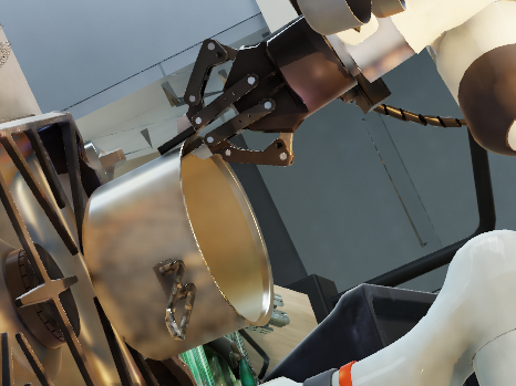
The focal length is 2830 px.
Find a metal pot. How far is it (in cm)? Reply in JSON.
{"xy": [146, 233], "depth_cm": 234.3}
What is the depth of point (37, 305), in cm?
240.8
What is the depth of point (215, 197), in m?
2.478
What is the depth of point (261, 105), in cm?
237.8
